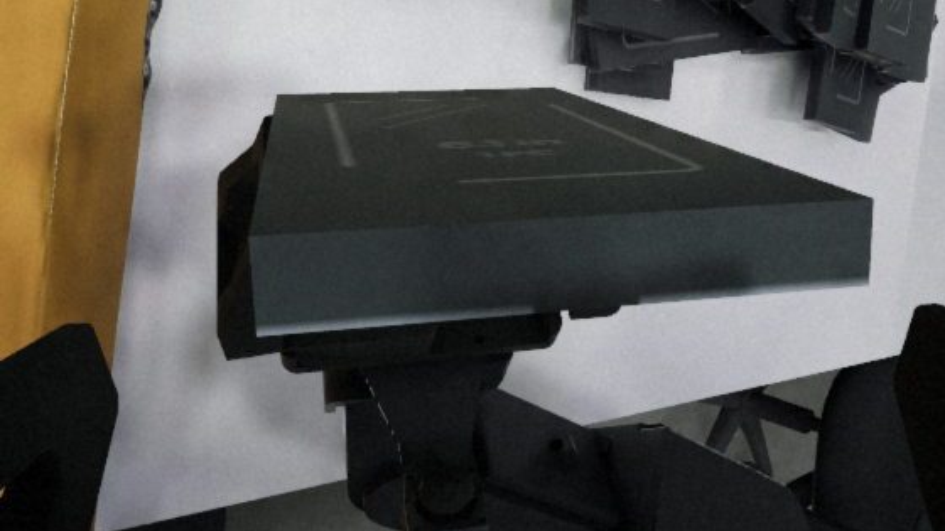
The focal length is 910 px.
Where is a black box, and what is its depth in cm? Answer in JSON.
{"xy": [360, 243], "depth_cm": 12.2}
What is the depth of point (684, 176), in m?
0.158
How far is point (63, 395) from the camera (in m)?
0.101
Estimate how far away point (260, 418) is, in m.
0.585
